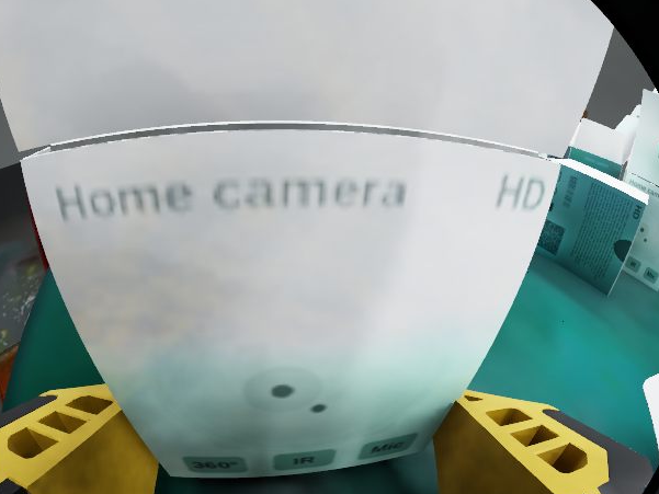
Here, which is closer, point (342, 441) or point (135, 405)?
point (135, 405)

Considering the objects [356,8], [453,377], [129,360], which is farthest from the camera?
[453,377]

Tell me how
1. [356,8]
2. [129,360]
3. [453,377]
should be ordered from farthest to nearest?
[453,377], [129,360], [356,8]

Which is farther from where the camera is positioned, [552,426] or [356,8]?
[552,426]

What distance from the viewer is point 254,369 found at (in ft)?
0.176

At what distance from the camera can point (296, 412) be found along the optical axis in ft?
0.207

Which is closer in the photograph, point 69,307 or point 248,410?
point 69,307

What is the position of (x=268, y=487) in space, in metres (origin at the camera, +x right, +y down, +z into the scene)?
(-0.020, 0.084, 0.087)

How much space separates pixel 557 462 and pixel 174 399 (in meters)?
0.086

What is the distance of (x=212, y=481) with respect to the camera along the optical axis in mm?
86

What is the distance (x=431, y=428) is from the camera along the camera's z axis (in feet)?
0.274

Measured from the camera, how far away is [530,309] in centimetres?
18.5

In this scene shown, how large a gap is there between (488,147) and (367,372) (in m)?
0.047

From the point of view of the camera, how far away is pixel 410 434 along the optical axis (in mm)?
82

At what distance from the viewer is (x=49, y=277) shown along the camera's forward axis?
0.576ft

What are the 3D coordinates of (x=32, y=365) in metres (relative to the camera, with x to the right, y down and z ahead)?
(-0.158, 0.063, 0.108)

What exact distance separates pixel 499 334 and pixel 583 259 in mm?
142

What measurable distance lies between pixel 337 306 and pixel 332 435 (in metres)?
0.045

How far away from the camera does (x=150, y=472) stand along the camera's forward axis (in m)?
0.064

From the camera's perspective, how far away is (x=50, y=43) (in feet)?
0.065

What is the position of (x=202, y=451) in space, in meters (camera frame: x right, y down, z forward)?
(-0.033, 0.054, 0.067)

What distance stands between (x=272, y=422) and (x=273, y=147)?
5.9 cm

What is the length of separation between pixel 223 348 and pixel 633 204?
29.1 cm
